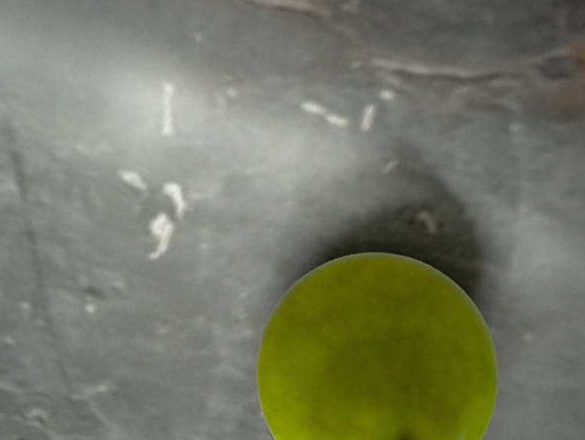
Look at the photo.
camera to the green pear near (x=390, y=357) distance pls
It's about 0.117 metres away.

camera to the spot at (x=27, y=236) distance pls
It's about 0.144 metres away.

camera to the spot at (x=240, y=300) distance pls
It's about 0.148 metres away.

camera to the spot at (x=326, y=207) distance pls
It's about 0.139 metres away.

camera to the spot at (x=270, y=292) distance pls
It's about 0.147 metres away.

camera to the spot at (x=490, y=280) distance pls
It's about 0.143 metres away.

